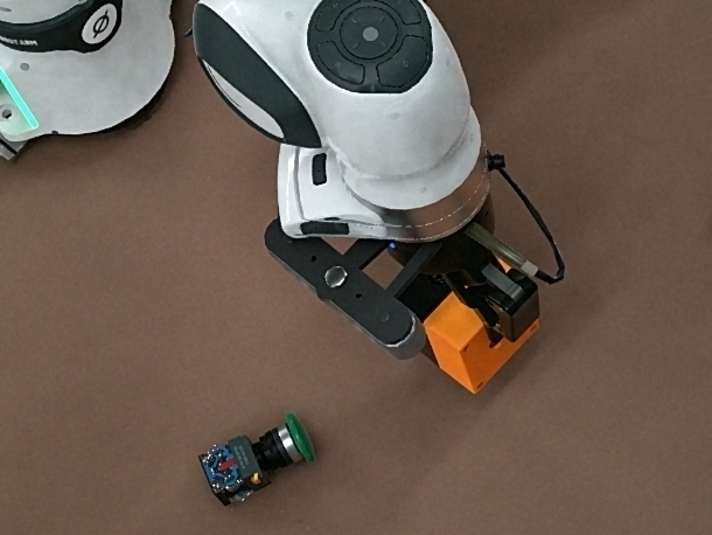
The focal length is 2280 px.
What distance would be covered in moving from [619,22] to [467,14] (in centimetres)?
12.1

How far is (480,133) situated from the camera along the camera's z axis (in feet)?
4.476

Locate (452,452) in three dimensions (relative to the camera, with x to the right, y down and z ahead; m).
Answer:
(0.069, 0.134, 1.655)

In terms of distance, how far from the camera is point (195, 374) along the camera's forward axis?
1.723 metres

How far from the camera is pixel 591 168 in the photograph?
1.732m

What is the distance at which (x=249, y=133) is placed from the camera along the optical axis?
1806mm

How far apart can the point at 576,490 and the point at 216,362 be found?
292mm

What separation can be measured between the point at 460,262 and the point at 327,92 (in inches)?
8.63

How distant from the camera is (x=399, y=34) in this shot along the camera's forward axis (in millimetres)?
1256

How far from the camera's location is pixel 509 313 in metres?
1.455

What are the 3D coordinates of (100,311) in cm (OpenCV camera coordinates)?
(-19.7, 3.4, 176.3)

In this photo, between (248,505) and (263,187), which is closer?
(248,505)

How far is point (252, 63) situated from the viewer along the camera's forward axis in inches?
51.66

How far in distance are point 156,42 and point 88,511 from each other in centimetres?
37.3

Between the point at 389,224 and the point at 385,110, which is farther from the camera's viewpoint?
the point at 389,224

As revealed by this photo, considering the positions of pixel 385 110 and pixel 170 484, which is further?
pixel 170 484

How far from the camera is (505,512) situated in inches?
64.08

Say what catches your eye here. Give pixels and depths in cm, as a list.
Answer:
- green push button (232,469): 164.9 cm
